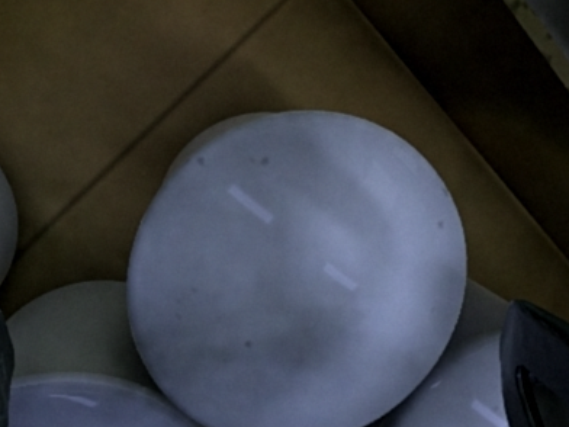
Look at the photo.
distance from camera to the surface at x=77, y=188?
19.5cm

what is distance of the surface at x=523, y=256 to the camera
24.2cm

Could you estimate how far the surface at x=70, y=324 is from the camera?
16.2cm

Now find how far the surface at x=267, y=7 is from the surface at x=70, y=324.
13.4cm

Checking: how far is the surface at x=160, y=63 from my camera right now?
19.0cm

Hey, which is nearer the camera, the surface at x=475, y=410 or the surface at x=511, y=343?
the surface at x=511, y=343

